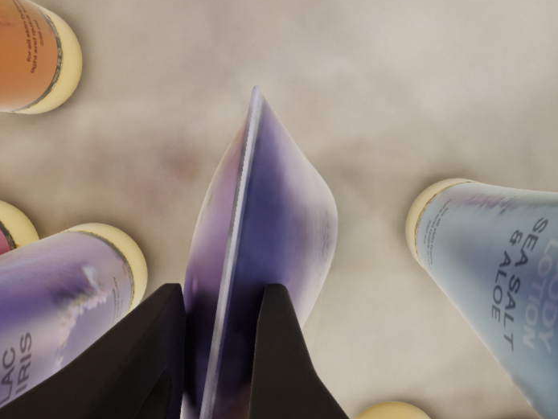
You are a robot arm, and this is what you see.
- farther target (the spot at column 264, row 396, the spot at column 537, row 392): spot at column 537, row 392
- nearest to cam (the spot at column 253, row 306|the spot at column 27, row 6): spot at column 253, row 306
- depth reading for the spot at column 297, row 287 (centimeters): 13
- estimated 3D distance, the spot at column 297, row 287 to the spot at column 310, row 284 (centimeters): 2
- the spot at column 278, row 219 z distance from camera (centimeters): 11
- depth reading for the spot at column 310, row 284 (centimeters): 15
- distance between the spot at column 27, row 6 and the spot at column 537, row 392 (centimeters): 22
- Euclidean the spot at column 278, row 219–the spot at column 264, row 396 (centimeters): 4
